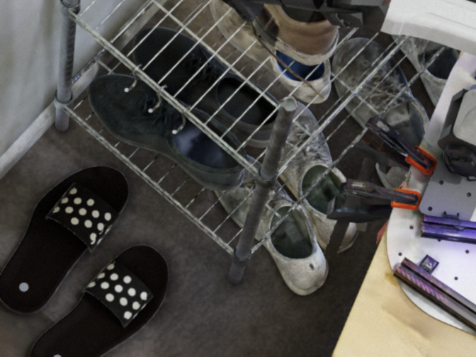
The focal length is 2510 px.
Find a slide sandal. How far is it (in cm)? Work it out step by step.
Pixel: (47, 263)
Endpoints: (3, 304), (112, 167)
Size in the image = √((112 − 3)² + (304 − 167)²) = 175 px
True size ≈ 28.8 cm
Depth = focal length × true size / size in the image = 2510 × 28.8 / 175 = 413.1 cm
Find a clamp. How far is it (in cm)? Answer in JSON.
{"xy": [409, 199], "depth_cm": 333.2}
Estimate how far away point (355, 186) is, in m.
3.311
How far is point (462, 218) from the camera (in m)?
3.328
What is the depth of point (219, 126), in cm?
393.8
